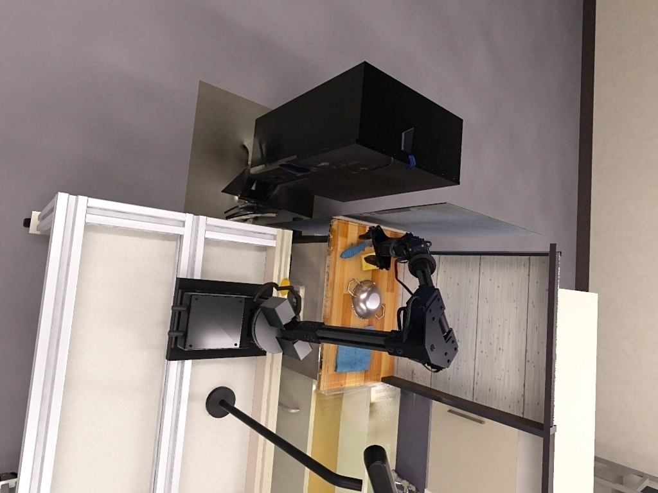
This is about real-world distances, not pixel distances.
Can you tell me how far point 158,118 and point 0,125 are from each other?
0.37 metres

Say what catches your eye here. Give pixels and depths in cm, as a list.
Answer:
- silver metal pan (370,305): 92.7 cm

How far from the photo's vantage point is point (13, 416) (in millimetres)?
925

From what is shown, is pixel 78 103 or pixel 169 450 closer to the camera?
pixel 169 450

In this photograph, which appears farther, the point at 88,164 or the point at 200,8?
the point at 200,8

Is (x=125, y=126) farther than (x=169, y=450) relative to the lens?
Yes

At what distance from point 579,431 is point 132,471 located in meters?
1.42

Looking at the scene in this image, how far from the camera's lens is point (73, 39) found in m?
1.01

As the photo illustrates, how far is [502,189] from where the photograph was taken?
2.47 m

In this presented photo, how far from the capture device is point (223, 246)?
779 millimetres

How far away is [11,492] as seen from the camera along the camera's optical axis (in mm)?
849

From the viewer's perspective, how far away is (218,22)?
1266 mm

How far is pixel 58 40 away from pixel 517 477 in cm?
145.5

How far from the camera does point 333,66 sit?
5.188ft

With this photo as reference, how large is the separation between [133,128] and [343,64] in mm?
902

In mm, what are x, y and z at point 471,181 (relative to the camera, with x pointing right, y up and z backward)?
(814, 373, -2236)

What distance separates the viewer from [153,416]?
691mm

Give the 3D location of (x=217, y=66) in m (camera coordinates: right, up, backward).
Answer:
(-0.360, 0.582, -1.263)
